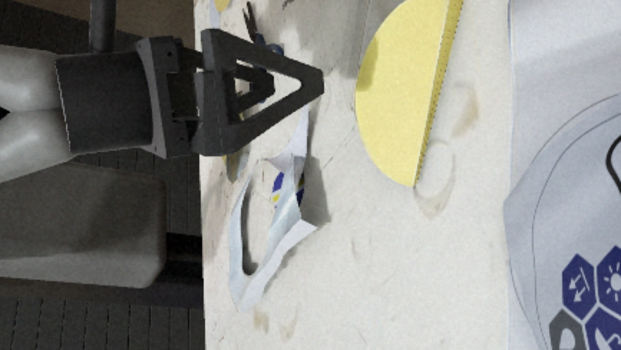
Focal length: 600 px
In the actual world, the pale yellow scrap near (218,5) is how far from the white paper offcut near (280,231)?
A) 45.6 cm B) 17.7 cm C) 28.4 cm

A)

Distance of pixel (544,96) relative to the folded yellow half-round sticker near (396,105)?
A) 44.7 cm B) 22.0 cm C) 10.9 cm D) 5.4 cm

C)

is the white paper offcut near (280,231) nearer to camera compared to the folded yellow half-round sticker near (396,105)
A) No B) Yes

A)

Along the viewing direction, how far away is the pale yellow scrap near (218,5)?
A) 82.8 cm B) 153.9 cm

A)

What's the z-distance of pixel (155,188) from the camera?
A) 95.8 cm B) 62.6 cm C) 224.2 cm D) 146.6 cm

A)

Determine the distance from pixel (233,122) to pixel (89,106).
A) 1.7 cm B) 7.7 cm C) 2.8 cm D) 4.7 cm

B)

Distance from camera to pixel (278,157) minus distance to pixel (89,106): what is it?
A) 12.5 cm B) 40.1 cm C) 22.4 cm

C)

